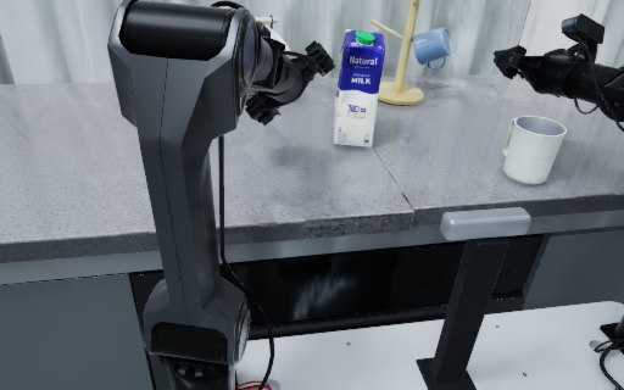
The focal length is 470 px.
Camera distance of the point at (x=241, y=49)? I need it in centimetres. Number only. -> 33.2
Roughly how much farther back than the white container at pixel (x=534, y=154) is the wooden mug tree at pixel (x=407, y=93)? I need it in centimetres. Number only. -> 36.1
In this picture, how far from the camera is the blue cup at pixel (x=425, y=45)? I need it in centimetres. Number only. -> 105.5
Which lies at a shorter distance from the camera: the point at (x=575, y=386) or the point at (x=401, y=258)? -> point at (x=575, y=386)
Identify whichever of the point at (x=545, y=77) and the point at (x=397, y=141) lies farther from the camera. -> point at (x=397, y=141)
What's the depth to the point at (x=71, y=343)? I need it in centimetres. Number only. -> 78.7
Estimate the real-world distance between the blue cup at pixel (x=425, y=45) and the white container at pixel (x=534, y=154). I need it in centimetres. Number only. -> 39.1
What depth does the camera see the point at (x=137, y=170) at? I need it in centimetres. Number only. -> 81.2
